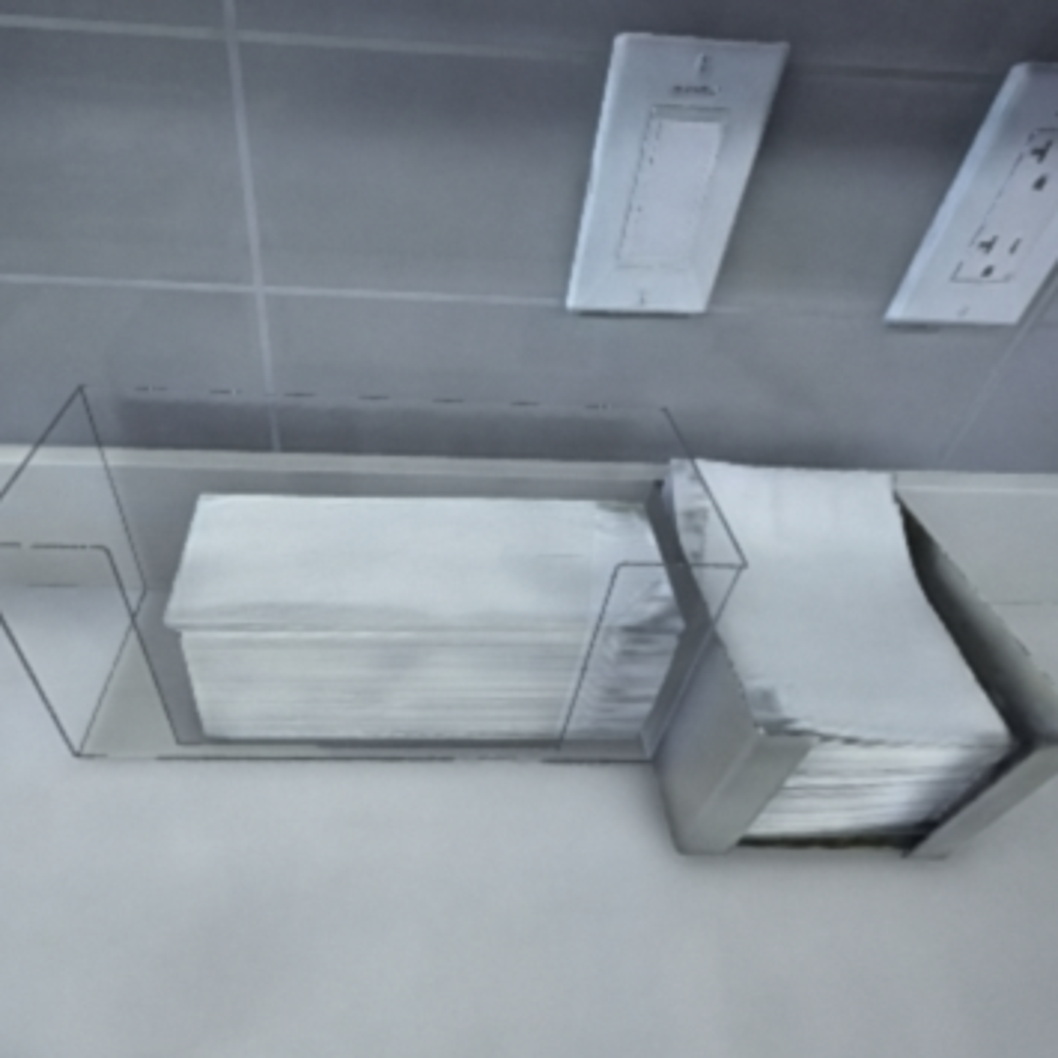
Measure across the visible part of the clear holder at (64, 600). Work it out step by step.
Actual size ≈ 19.0 cm
Edge pixels: (345, 759), (359, 396)
Apparent size = sqrt((359 - 345)^2 + (759 - 396)^2) = 363 px
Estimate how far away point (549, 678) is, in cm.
33.3
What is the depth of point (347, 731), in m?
0.36
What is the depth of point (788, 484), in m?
0.36
